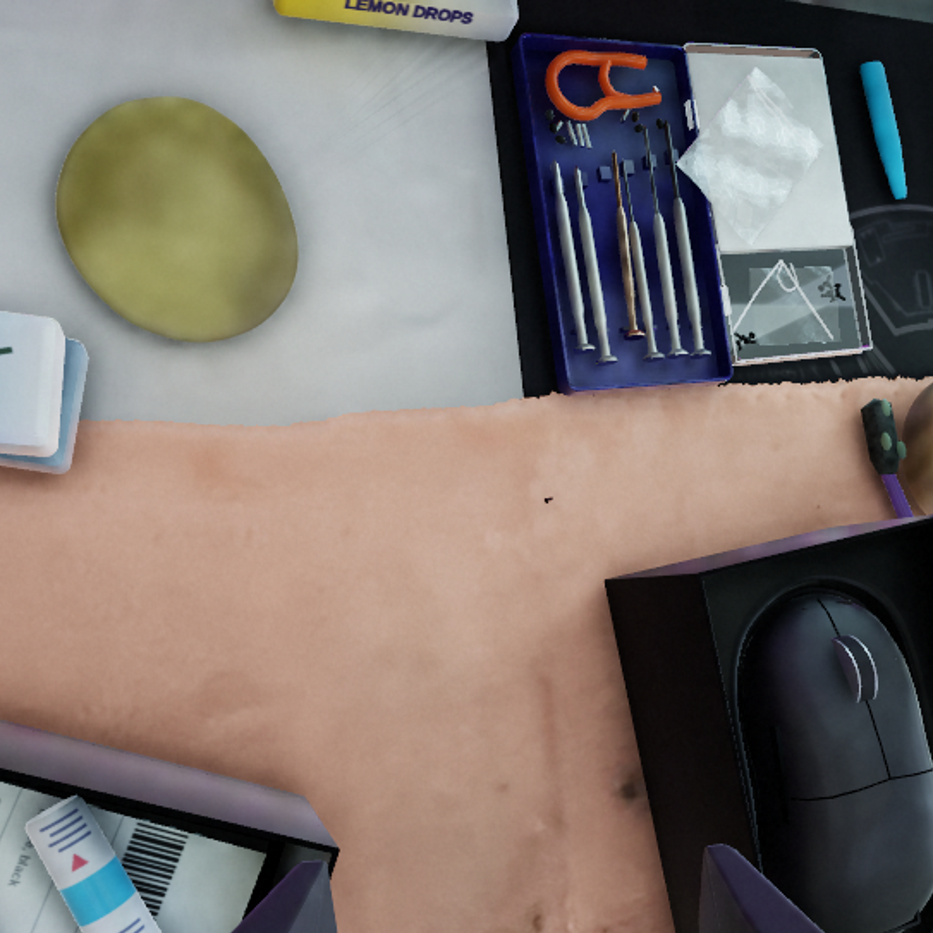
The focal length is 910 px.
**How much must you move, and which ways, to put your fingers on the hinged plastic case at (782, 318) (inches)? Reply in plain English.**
In the end effector's own frame, reaching the hinged plastic case at (782, 318) takes a move of 4.5 in right, 0.5 in up and 11.6 in forward.

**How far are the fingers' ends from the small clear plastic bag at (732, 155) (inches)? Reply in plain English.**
The distance from the fingertips to the small clear plastic bag at (732, 155) is 13.0 in.

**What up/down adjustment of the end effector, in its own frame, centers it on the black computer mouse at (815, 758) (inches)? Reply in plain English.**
The TCP, moving up or down in the tool frame to center on the black computer mouse at (815, 758), needs to go 4.0 in down.

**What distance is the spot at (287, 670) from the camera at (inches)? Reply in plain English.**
Seen from the camera, the spot at (287, 670) lies at a depth of 11.8 in.

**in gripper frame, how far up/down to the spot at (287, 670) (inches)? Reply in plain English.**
The TCP, moving up or down in the tool frame to center on the spot at (287, 670), needs to go 3.1 in down.

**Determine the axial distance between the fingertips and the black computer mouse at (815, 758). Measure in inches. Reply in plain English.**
The remaining forward travel before the fingers are even with the black computer mouse at (815, 758) is 6.1 in.

